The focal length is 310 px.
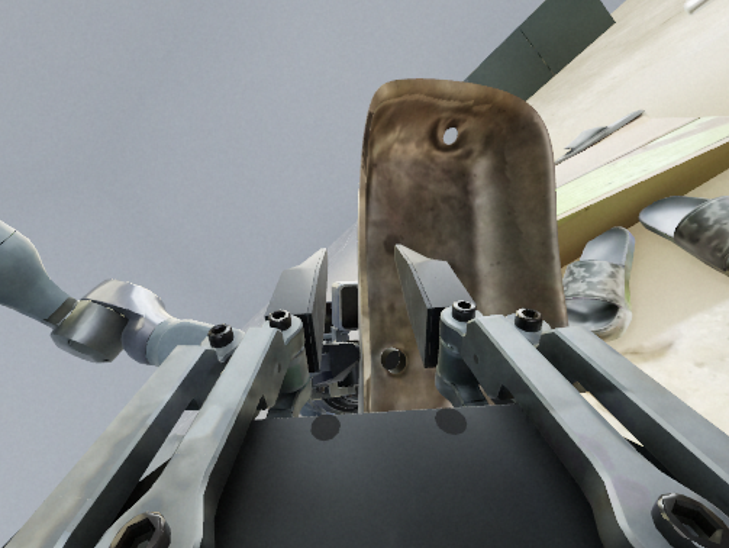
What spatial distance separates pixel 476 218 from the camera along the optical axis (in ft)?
0.618

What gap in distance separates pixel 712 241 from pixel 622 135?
59.1 cm

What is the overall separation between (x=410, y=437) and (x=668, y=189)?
873 millimetres

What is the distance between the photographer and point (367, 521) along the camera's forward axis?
3.8cm

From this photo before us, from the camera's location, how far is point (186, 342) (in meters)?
0.393

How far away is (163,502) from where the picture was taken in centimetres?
3.4

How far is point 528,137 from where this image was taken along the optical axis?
17.2 cm

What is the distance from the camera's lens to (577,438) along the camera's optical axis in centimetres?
4.1

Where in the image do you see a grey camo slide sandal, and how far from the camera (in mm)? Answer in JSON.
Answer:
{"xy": [719, 232], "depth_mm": 485}

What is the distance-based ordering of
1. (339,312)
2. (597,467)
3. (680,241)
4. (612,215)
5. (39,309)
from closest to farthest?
1. (597,467)
2. (339,312)
3. (39,309)
4. (680,241)
5. (612,215)

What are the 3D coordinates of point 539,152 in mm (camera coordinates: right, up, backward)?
(91, 65, -169)

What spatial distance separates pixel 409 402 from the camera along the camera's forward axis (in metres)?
0.172

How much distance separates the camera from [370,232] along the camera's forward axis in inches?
6.51

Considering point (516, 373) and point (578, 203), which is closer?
point (516, 373)

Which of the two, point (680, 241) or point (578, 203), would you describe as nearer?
point (680, 241)

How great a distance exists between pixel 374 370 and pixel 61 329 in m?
0.484

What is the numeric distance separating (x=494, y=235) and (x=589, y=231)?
671 millimetres

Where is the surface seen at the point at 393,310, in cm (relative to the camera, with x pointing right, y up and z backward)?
(1.4, -1.9, -17.0)
